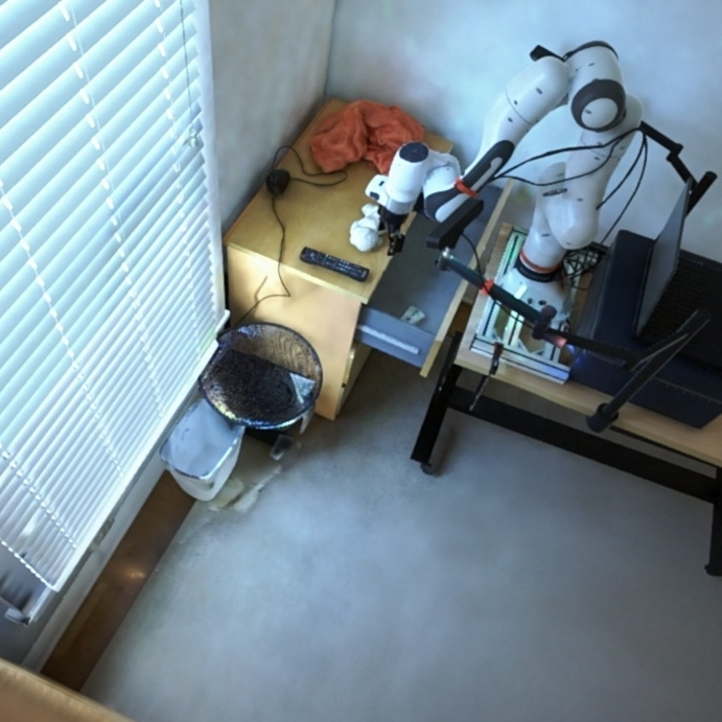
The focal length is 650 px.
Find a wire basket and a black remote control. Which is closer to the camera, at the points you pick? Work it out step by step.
Wire basket: pixel (312, 351), depth ≈ 212.4 cm
Black remote control: pixel (305, 256), depth ≈ 191.4 cm
Comparison: 191.4 < 212.4
Answer: black remote control
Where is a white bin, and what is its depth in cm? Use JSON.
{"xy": [200, 460], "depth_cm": 239.4}
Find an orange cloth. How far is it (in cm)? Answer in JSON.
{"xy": [380, 123], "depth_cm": 212.5}
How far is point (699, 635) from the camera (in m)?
2.252
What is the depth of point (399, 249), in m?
1.787
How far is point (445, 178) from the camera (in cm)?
157.7
